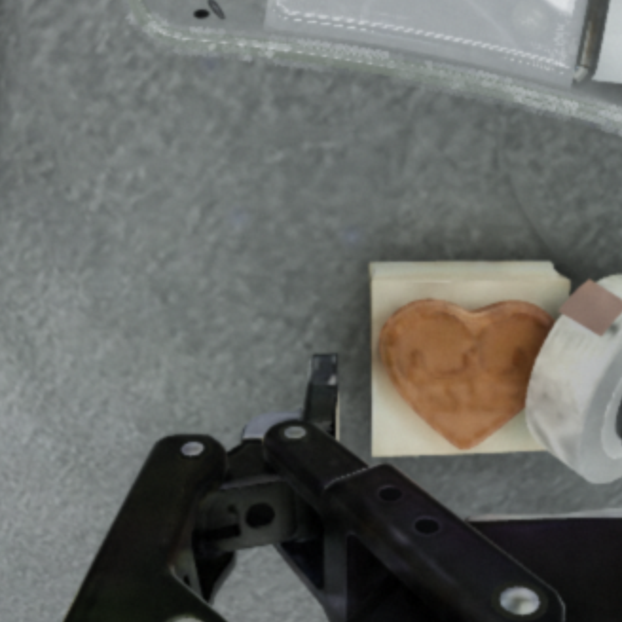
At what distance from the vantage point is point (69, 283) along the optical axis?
0.578 feet

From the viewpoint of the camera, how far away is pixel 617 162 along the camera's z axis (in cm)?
15.6

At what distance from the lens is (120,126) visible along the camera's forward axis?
161mm

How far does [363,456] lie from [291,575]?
58mm

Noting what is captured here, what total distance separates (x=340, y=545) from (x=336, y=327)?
0.296ft

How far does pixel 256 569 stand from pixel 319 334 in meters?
0.094

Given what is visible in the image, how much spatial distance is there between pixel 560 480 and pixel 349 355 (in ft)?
0.279

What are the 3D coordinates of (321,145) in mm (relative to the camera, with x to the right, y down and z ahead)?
(2, -43, 161)

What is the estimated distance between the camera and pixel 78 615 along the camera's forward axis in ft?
0.235

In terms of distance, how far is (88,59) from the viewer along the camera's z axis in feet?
0.509

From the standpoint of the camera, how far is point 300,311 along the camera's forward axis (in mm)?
177

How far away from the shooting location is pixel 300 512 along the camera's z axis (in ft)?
0.378

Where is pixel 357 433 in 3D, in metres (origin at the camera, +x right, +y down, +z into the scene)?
(0.014, 0.037, 0.191)

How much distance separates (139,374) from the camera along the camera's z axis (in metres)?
0.187

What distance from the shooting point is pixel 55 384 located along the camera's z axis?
0.627 ft

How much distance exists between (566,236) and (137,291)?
122 millimetres

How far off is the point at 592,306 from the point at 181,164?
11.1cm

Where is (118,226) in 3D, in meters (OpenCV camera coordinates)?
(-0.054, -0.024, 0.172)
